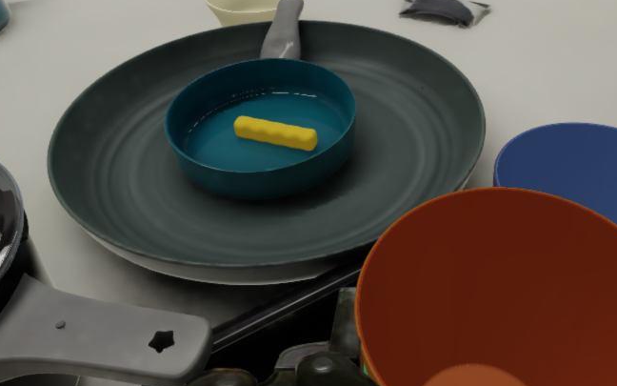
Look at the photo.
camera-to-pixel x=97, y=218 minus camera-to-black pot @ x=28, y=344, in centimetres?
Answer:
12.7 cm
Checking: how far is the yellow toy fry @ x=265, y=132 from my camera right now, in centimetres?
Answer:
35.9 cm
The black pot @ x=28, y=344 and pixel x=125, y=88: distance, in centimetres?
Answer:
24.8 cm
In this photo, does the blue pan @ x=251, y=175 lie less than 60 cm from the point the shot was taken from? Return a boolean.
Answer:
true
